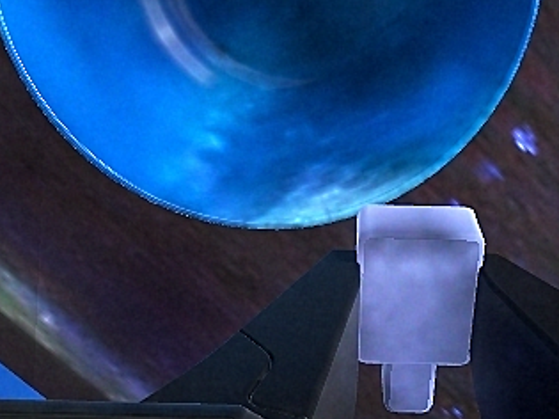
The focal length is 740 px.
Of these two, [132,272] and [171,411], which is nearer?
[171,411]

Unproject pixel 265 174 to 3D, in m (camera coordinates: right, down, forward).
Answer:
(-0.003, -0.007, 0.147)

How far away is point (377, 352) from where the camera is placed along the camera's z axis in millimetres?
106

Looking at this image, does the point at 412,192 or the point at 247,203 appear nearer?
the point at 247,203

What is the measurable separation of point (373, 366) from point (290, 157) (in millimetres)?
70

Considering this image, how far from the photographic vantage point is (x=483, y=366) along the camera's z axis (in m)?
0.095

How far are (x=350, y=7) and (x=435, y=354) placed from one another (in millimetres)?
90

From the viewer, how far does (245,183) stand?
5.62 inches

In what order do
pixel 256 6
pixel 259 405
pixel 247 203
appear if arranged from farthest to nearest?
1. pixel 256 6
2. pixel 247 203
3. pixel 259 405

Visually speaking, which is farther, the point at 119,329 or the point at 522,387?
the point at 119,329

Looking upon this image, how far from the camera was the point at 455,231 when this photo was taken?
0.321ft

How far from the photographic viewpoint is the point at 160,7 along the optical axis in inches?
6.43

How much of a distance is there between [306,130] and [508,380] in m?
0.086

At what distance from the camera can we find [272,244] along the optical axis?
0.611 feet

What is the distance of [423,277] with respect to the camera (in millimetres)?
100

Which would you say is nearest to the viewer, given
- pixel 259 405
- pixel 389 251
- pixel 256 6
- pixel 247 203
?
pixel 259 405

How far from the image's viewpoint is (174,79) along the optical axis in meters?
0.162

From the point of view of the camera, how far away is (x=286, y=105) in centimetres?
16.7

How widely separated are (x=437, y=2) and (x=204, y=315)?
0.317 ft

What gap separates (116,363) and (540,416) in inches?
5.56

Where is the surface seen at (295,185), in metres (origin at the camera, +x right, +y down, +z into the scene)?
(0.003, -0.005, 0.142)

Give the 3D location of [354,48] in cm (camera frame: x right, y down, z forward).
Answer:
(1.7, -3.6, 16.6)

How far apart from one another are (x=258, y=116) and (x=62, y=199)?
0.183 feet
